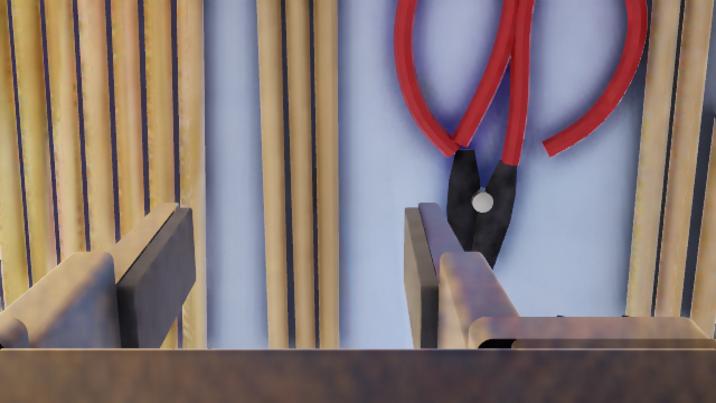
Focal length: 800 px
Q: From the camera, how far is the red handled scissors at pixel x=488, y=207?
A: 306 mm
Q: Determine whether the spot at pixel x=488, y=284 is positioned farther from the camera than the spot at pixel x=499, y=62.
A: no
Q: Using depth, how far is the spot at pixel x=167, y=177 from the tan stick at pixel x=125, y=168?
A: 16 mm
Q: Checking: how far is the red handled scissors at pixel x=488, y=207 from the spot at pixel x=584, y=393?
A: 237 mm
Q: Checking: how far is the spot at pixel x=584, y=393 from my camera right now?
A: 71 mm
